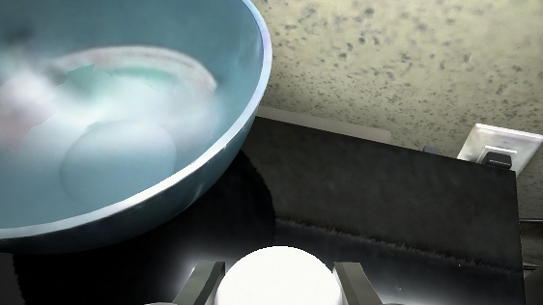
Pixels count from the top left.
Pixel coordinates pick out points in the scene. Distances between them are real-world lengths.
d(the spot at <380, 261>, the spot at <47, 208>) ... 28.1 cm
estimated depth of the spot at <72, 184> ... 40.0 cm
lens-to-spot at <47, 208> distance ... 37.3 cm
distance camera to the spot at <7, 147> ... 39.7 cm
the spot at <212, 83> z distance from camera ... 42.0 cm
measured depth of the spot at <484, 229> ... 36.5 cm
